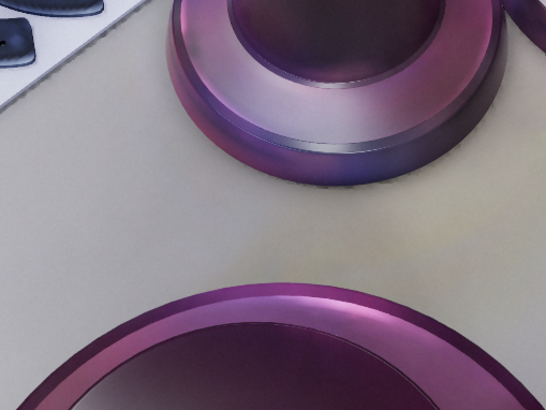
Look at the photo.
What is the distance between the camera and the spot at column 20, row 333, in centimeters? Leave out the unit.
21.5

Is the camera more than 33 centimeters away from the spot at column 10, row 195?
no

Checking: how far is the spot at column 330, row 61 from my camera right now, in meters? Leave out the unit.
0.214

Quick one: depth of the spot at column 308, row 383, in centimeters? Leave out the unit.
8.1

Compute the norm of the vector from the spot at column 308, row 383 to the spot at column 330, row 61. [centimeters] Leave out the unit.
14.1

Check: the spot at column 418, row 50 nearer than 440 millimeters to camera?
yes

